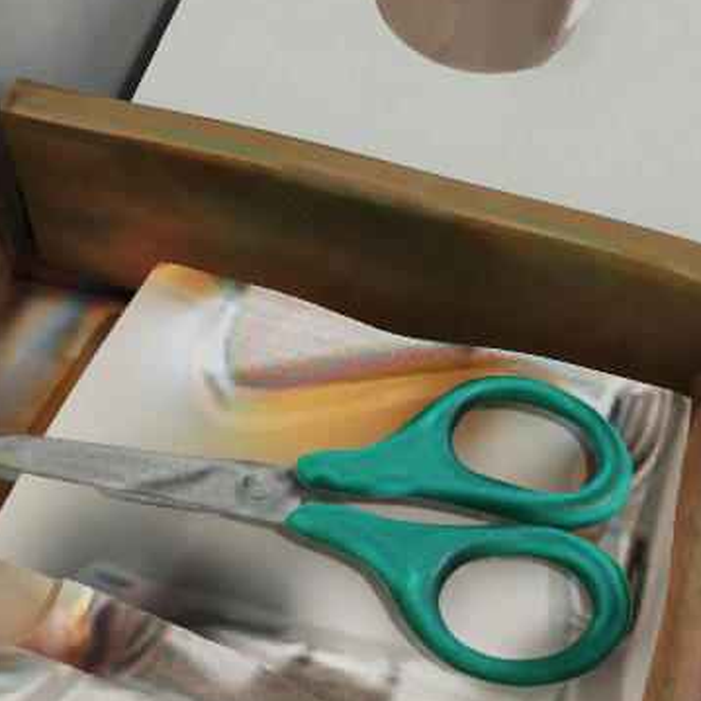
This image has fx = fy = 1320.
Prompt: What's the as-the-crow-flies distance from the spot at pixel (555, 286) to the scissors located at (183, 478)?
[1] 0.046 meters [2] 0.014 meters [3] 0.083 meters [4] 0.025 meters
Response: [3] 0.083 meters

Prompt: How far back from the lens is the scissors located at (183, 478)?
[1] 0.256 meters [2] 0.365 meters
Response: [1] 0.256 meters

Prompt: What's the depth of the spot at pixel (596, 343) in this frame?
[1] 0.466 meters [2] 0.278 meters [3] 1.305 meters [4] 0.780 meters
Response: [2] 0.278 meters

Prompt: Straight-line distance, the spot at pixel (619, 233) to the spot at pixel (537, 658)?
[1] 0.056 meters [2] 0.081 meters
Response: [2] 0.081 meters

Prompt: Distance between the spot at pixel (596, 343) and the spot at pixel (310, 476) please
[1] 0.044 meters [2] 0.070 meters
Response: [2] 0.070 meters

